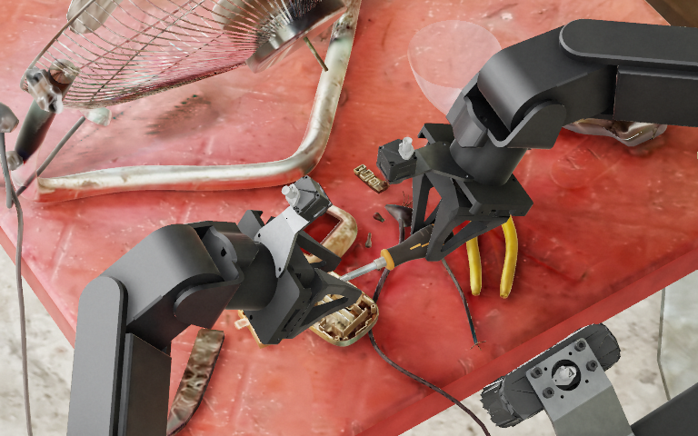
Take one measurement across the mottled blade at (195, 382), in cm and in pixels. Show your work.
Physical size ≈ 2.4 cm
Opposite edges: (181, 378), (207, 387)
Size in pixels = √((207 - 181)² + (387 - 378)²) = 28 px
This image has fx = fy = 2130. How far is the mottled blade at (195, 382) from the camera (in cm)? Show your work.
Depth = focal length · physical size / size in pixels = 2130 · 2.4 / 28 = 182.6 cm
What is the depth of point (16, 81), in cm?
213.4
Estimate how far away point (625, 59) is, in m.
1.743
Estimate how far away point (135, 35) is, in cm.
209.4
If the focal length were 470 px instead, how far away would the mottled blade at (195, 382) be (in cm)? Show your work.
Depth = focal length · physical size / size in pixels = 470 · 2.4 / 28 = 40.3 cm
